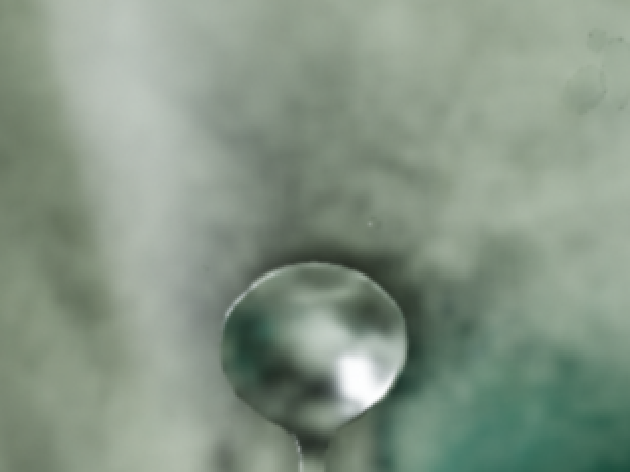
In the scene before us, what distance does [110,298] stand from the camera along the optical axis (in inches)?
7.19

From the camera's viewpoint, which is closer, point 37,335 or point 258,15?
point 258,15

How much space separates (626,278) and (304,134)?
90 millimetres

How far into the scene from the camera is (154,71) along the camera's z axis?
16.5 cm

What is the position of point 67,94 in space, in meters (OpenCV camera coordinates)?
(-0.057, -0.032, 0.166)

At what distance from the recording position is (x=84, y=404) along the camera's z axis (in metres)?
0.192

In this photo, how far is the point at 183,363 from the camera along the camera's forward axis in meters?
0.189

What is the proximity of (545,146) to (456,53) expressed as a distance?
0.031 metres

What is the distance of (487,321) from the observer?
0.613 feet

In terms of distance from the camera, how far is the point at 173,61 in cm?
16.5

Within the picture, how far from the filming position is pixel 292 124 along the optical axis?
17.0cm

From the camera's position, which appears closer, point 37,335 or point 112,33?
point 112,33

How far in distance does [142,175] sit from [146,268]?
24 millimetres

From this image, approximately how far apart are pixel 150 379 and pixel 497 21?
0.406 feet

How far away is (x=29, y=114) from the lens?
0.168 meters

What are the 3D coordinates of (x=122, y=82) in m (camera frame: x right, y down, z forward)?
(-0.044, -0.035, 0.166)
